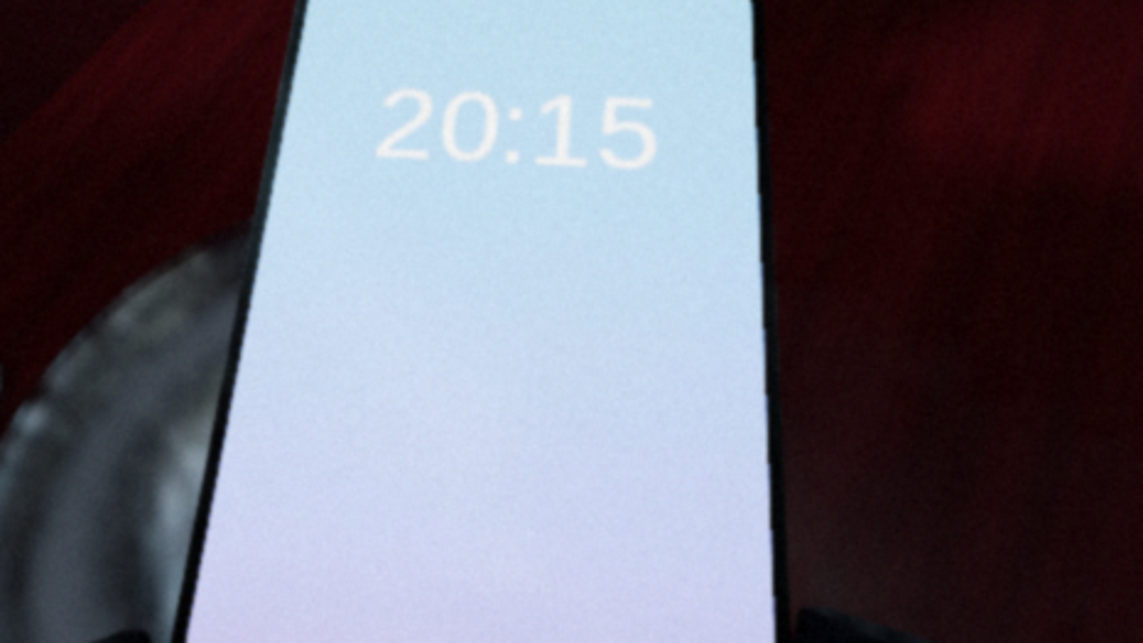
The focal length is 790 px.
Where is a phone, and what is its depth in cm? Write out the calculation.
Location: (435, 312)
Opposite edges: (191, 538), (787, 538)
Apparent size = 787 − 191 = 596 px
Real size ≈ 7.5 cm
Distance from the camera = focal length × real size ÷ apparent size = 790 × 7.5 ÷ 596 = 9.9 cm
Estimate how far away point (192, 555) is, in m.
0.101
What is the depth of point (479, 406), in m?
0.105
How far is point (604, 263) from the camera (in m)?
0.111
